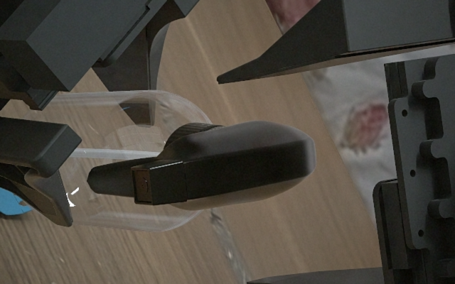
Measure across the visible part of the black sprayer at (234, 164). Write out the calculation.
Physical span ≈ 8.8 cm
Endpoints: (90, 170), (316, 162)
Span in the image = √((316 − 90)² + (170 − 162)²) = 226 px
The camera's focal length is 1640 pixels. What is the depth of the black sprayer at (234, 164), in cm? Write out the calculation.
Distance from the camera = focal length × physical span / span in the image = 1640 × 8.8 / 226 = 63.9 cm
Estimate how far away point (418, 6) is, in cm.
56.9
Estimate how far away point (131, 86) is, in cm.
73.3
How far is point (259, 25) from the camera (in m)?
1.278
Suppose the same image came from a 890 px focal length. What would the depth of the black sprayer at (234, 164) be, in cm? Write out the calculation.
Distance from the camera = focal length × physical span / span in the image = 890 × 8.8 / 226 = 34.7 cm
